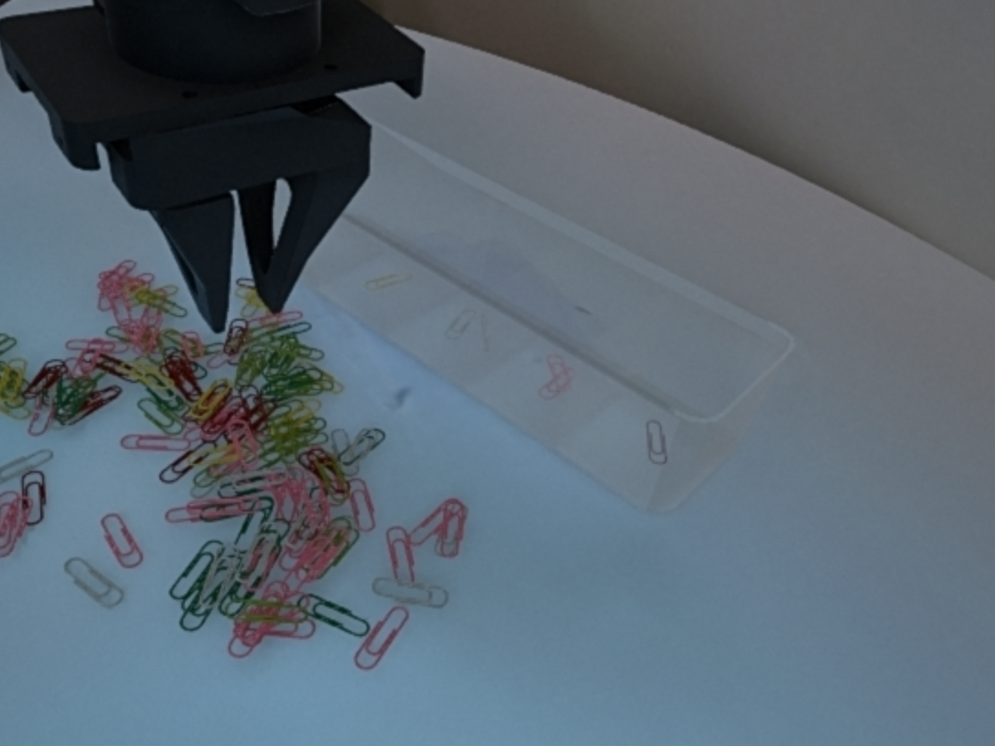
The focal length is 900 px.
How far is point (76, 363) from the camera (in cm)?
39.7
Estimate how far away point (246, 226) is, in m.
0.31
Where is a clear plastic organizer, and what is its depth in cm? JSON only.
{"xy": [420, 248], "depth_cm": 43.4}
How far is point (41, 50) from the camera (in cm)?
23.4
